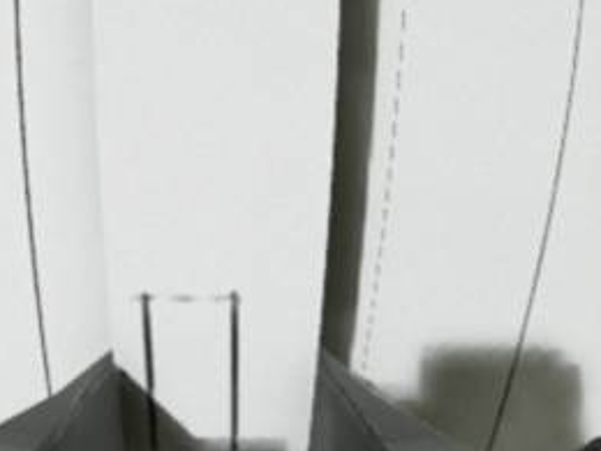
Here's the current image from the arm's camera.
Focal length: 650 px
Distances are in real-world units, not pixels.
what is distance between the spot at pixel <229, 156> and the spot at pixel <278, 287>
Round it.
3 centimetres.
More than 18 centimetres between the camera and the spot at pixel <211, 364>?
No.
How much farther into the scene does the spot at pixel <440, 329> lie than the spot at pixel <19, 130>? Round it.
2 centimetres.
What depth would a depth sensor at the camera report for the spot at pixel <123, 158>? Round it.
11 centimetres.
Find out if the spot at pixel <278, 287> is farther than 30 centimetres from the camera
No.
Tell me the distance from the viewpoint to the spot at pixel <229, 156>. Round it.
12 centimetres.
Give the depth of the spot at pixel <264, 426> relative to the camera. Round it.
14 centimetres.
